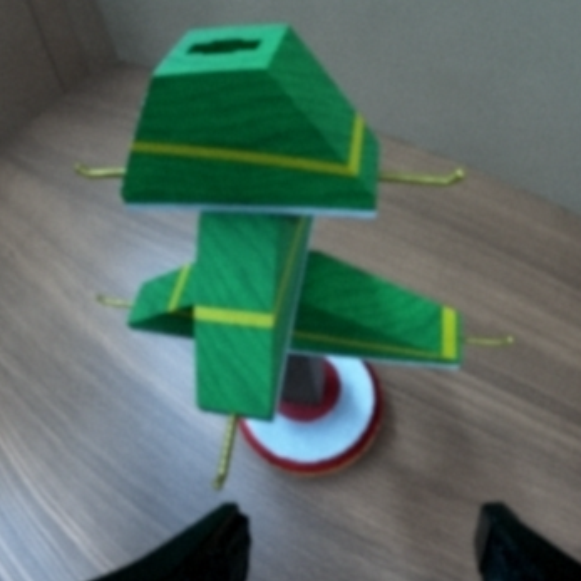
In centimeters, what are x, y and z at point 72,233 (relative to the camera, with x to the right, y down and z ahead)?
(-26.4, -6.5, 48.4)

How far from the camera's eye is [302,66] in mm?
106

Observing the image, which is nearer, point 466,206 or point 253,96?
point 253,96

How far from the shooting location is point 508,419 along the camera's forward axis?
30.9 cm

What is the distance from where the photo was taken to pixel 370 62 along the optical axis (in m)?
0.44

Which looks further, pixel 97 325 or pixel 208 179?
pixel 97 325

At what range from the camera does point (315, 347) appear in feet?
0.68

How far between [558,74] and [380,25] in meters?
0.19

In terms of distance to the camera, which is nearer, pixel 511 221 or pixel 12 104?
pixel 511 221

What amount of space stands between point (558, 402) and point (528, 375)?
36 mm

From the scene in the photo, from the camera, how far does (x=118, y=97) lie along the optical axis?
0.65m

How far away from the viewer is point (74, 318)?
41.6cm

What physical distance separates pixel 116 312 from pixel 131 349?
47 millimetres

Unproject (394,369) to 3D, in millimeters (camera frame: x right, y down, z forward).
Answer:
(84, 65, 348)

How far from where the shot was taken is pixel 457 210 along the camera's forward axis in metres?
0.43

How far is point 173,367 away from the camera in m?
0.37

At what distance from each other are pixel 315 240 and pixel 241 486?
24.0 centimetres
